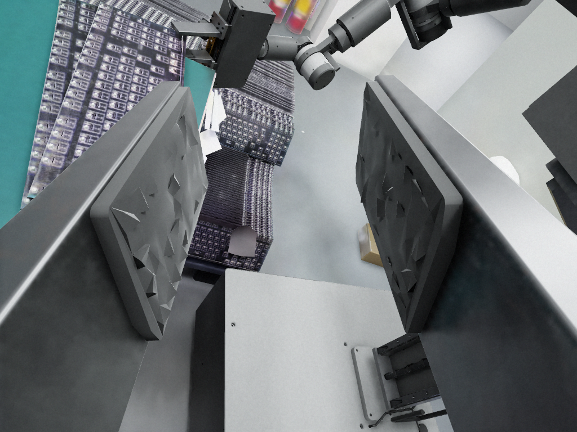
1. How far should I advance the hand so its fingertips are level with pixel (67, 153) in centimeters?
25 cm
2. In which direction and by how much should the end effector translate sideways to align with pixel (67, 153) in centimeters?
21 cm left
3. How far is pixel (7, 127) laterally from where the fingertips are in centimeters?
27 cm left
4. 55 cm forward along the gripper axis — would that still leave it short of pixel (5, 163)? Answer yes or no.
no
